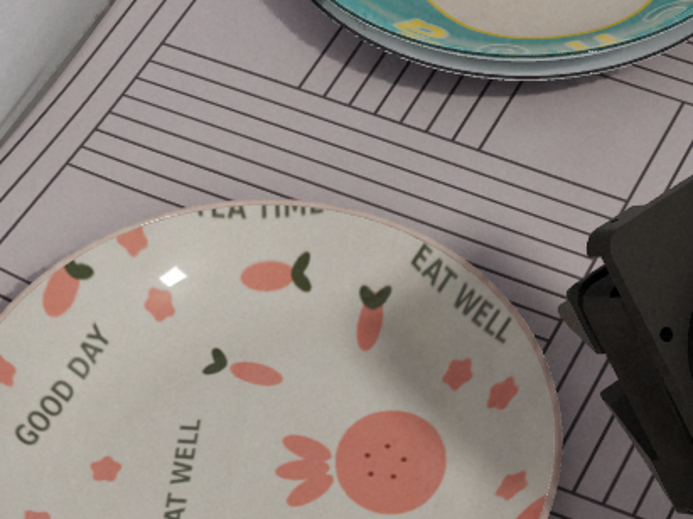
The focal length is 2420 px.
What distance separates the point at (523,101) from the camera? -> 912 millimeters
What distance separates the point at (341,2) from the camera? -> 889 millimeters
What distance separates the point at (626,127) from the camera? -> 903 millimeters
What distance separates the point at (596,430) from the camera? -> 815 millimeters
What distance separates the point at (510,243) from the camera? -> 868 millimeters
What distance separates the point at (506,251) from the camera? -> 866 millimeters
